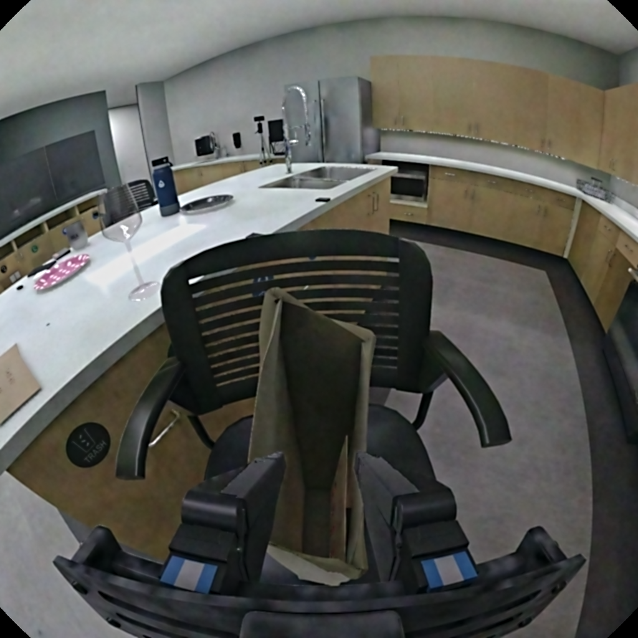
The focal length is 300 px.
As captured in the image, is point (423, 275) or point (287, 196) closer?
point (423, 275)

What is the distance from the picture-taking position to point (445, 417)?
1275 mm

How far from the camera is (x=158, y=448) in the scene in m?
0.57

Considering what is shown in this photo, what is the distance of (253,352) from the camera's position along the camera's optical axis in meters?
0.56

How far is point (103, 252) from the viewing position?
80.9 centimetres

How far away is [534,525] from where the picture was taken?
76.2 centimetres

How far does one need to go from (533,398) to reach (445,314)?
84.6 centimetres

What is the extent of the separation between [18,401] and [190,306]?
0.36m

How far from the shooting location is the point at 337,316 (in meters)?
0.54

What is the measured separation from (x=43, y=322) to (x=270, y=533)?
2.411ft

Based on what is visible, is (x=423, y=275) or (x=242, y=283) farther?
(x=242, y=283)

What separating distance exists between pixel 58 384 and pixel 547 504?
1615 mm

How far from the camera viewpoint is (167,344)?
1.813 feet

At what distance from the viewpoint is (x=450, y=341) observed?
1.597ft

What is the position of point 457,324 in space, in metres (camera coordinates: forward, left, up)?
(1.831, -0.925, -0.035)

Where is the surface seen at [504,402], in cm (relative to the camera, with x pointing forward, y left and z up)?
(128.9, -96.7, -43.6)

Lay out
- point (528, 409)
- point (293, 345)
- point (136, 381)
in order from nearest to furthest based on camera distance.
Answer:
point (293, 345) < point (136, 381) < point (528, 409)
